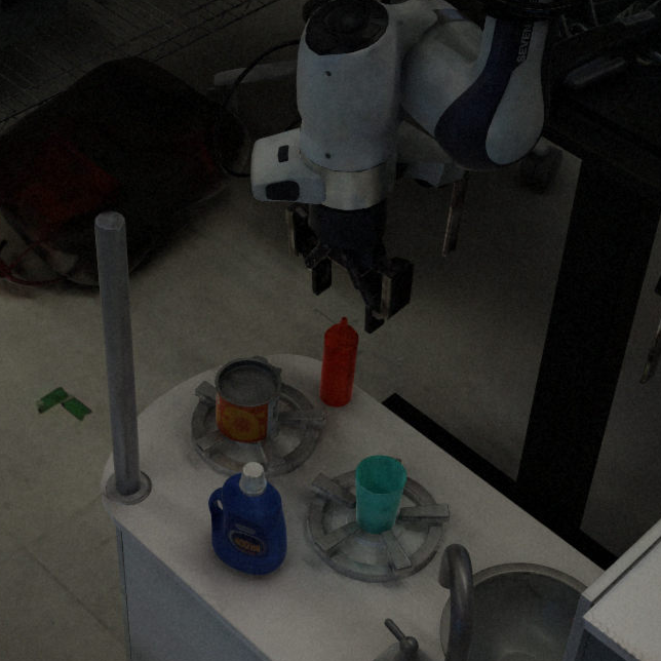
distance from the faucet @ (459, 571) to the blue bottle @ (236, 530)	0.8 feet
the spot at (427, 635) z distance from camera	4.5 feet
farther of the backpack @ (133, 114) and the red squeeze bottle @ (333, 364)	The backpack
